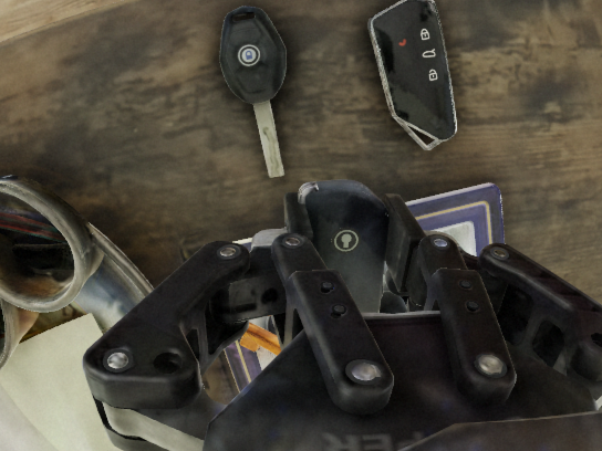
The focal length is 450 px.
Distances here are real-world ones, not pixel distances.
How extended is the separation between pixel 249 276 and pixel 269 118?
0.122 metres

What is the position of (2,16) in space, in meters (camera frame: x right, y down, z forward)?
(-0.723, -0.516, 0.848)

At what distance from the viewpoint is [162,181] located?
237 millimetres

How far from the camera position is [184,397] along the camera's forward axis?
80 millimetres

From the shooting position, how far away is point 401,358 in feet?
0.294

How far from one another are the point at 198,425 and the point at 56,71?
0.715ft

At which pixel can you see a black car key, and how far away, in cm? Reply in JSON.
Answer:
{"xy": [258, 81], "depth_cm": 21.1}

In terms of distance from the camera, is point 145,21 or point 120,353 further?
point 145,21

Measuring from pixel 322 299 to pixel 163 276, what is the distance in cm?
18.1

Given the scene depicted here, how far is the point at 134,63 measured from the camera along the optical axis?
216 mm

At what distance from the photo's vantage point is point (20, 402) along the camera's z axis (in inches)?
10.60

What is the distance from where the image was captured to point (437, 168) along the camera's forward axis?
0.785 ft

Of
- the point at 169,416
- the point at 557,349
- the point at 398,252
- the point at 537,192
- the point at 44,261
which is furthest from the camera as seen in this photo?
the point at 537,192

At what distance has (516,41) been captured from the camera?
0.217 m

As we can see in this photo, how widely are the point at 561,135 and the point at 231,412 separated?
0.247 m

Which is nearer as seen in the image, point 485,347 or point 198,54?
point 485,347

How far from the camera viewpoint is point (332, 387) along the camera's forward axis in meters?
0.077

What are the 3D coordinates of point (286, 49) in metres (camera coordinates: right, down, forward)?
(-0.007, -0.090, 0.217)
